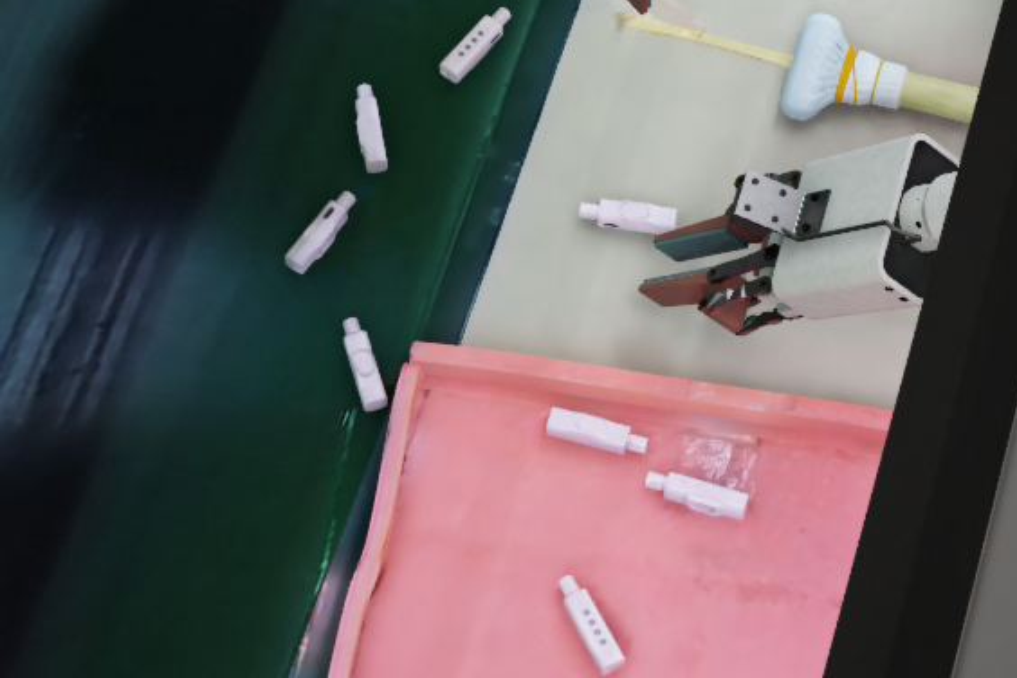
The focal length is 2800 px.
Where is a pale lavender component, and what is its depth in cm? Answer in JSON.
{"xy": [641, 211], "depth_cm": 163.5}
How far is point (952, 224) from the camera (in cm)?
74.4
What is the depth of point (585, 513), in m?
1.542
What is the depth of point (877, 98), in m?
1.672
